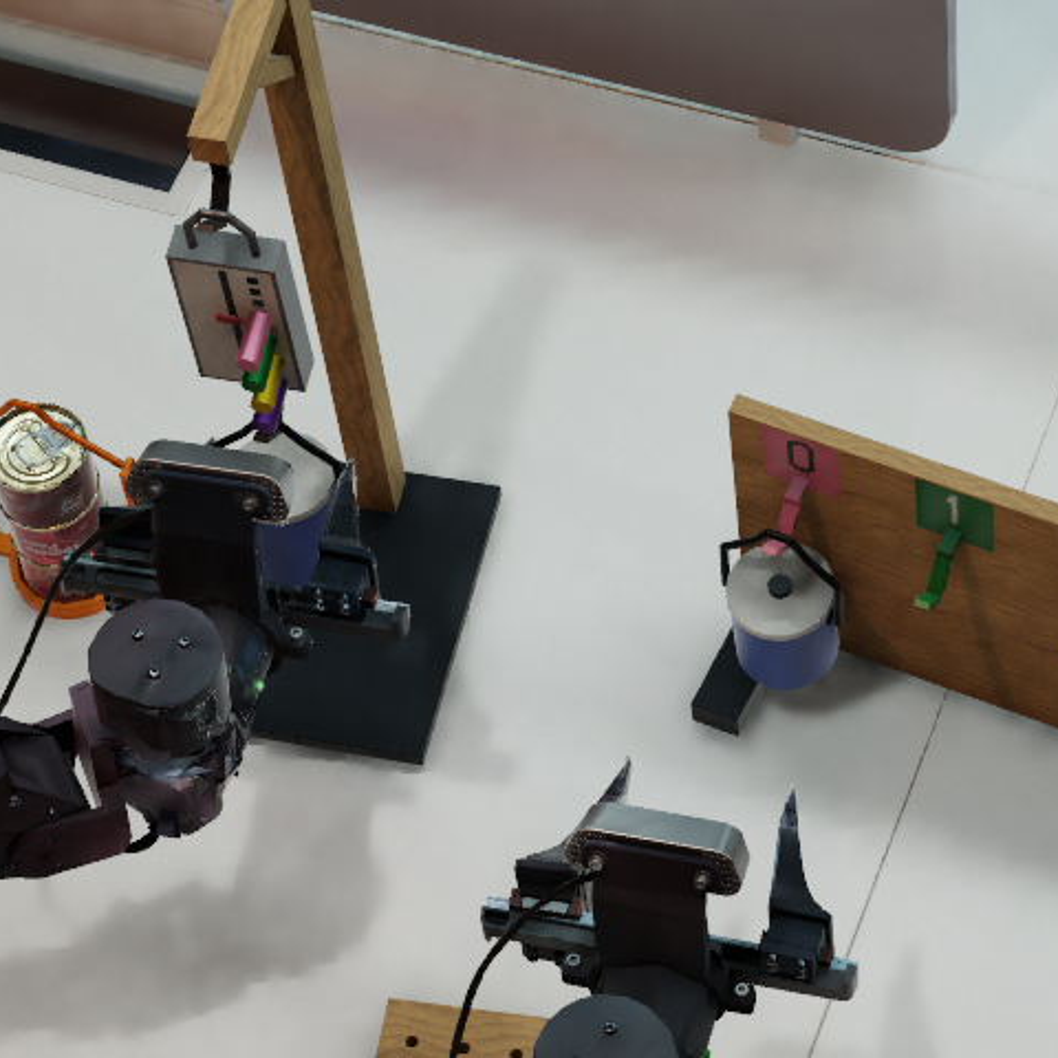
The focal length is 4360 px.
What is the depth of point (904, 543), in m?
2.13
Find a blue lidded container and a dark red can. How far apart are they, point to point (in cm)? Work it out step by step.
Blue lidded container: pixel (807, 609), depth ≈ 215.4 cm
Dark red can: pixel (76, 483), depth ≈ 223.5 cm
Gap in the image plane ≈ 37.3 cm
Depth gap = 223.5 - 215.4 = 8.1 cm
Distance = √(gap in the image plane² + depth gap²) = √(37.3² + 8.1²) = 38.2 cm
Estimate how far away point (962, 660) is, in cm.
219.7
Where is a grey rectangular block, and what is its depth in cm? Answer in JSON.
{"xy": [217, 322], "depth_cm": 201.4}
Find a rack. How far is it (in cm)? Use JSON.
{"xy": [951, 556], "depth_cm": 209.3}
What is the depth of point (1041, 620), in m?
2.13
